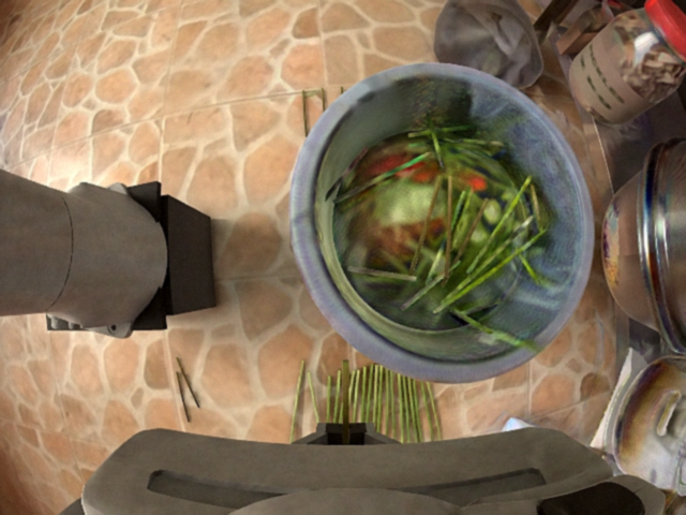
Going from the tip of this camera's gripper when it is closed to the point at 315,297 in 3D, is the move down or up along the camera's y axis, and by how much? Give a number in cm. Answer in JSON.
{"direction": "up", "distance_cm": 7.7}

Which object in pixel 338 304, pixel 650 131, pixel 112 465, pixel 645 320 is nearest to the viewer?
pixel 112 465

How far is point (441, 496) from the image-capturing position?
9.2cm

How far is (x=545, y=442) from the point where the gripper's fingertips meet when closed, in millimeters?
113

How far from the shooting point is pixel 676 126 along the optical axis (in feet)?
1.503

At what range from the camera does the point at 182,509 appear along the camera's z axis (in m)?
0.075

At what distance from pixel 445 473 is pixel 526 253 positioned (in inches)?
10.59

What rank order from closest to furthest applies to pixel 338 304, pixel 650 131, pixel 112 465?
pixel 112 465
pixel 338 304
pixel 650 131

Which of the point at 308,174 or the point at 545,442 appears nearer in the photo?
the point at 545,442

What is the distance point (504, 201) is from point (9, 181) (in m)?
0.409

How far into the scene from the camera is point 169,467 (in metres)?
0.099

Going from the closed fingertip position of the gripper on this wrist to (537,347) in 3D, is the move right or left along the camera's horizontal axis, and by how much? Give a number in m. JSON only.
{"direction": "right", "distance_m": 0.149}

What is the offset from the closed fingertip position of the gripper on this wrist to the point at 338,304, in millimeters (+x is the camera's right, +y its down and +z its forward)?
(-5, -73, 41)

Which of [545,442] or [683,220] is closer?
[545,442]

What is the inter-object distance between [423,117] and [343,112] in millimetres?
104

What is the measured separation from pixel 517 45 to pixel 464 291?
439mm

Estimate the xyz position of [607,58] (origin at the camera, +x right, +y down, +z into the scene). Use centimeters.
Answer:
(39.9, -30.0, 33.4)

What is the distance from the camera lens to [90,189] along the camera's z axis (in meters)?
0.267

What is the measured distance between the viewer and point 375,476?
105 millimetres

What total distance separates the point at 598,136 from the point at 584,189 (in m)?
0.348

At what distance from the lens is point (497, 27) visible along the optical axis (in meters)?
0.415

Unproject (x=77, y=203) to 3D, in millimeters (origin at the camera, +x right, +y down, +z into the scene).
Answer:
(-228, -47, 225)

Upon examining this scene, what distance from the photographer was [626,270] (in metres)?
0.350

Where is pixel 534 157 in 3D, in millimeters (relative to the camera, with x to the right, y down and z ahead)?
(179, -94, 270)

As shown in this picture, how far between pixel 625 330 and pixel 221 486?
62.2 centimetres

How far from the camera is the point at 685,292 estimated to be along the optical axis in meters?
0.242

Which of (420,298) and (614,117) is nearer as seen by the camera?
(420,298)
